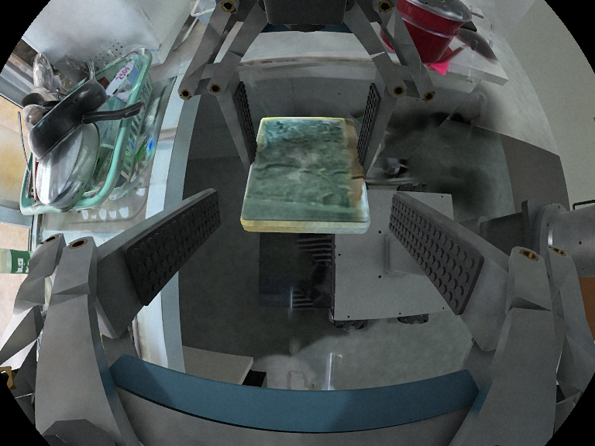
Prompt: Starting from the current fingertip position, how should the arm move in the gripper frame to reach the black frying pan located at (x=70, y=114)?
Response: left: 39 centimetres, up: 13 centimetres and forward: 12 centimetres

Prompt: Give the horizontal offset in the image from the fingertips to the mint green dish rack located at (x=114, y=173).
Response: left: 30 centimetres

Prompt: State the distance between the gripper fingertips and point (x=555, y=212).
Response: around 40 centimetres

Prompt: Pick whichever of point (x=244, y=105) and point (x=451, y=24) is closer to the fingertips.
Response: point (x=244, y=105)

